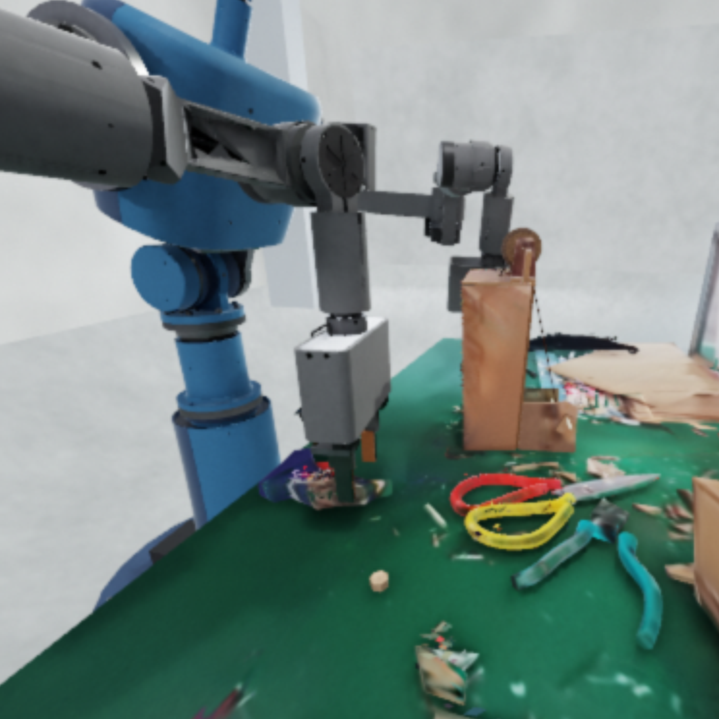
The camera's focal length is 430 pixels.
The cardboard tower model at column 509, row 312 lies at roughly 473 mm from the camera.
The 3D distance between pixel column 460, row 468 and the cardboard tower model at column 509, row 312 comes to 195 mm.
As the crow flies, the flat cardboard sheet at column 685, row 375 to pixel column 391, row 194 is 705 mm.
